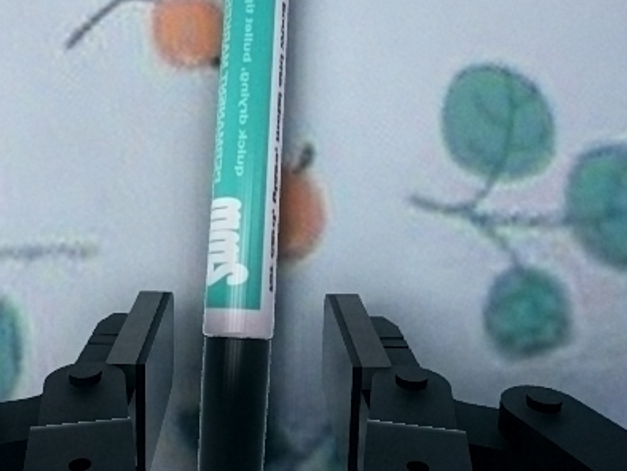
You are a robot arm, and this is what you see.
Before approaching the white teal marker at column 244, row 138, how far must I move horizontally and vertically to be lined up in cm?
Move 0 centimetres left and 4 centimetres up.

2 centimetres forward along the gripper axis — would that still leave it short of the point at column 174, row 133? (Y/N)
Y

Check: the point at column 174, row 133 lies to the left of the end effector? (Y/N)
Y

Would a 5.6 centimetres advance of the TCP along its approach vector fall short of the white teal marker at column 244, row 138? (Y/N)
N

